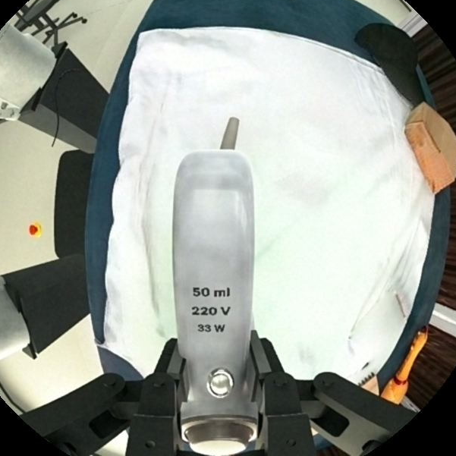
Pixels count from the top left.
How far left/right must the TCP travel to sit in line with the brown box at [426, 150], in cm? 34.4 centimeters right
How far in front of the end effector tip, along its axis, is the brown box at [426, 150], in cm? About 8.7 centimeters
How far do you have to raise or lower the gripper, in its own frame, to point straight at the brown box at [426, 150], in cm? 17.8 centimeters up
